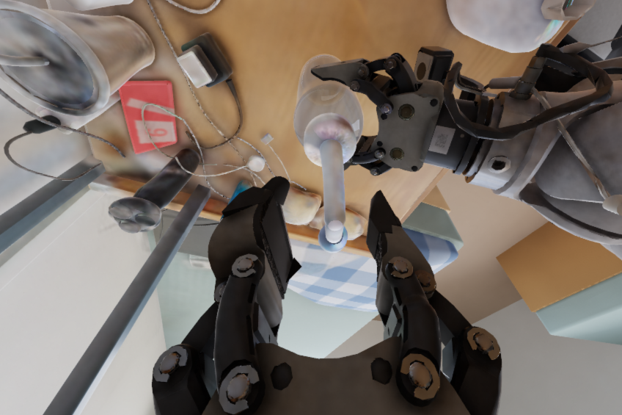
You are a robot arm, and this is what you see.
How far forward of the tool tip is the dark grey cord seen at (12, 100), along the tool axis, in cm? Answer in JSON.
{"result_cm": 13.8}
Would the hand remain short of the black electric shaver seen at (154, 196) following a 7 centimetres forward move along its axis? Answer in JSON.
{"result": true}
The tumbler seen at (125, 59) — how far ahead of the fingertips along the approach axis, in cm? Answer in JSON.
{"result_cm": 17.8}
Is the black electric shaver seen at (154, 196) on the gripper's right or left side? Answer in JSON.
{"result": "left"}
